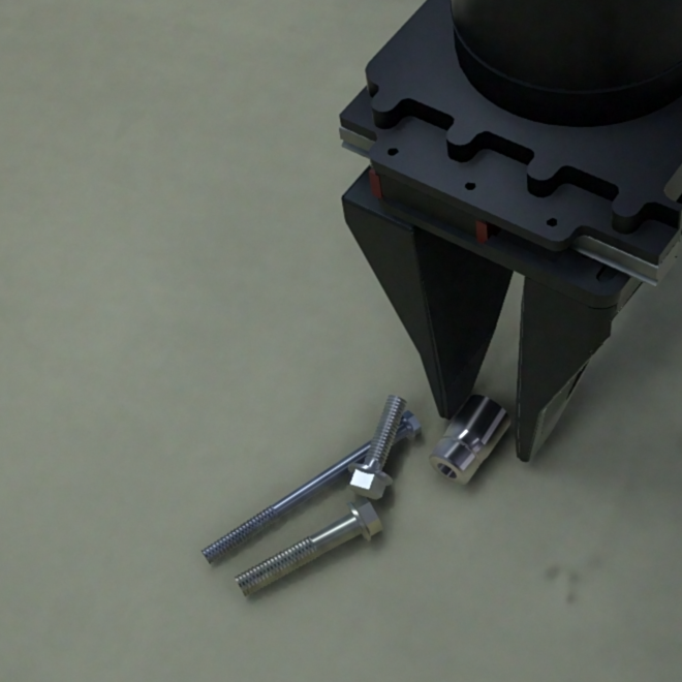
distance from the long thin metal rod near x=359, y=456 to the short silver bolt near x=373, y=485 is roughly 1.2 centimetres
The depth of the short silver bolt near x=373, y=485 is 38.2 centimetres.
Measured in 3D, the distance from the silver socket near x=476, y=442 to the thick silver bolt near x=295, y=556 is 5.5 centimetres.
Pixel x=156, y=583 lies at roughly 38.3 centimetres from the camera.
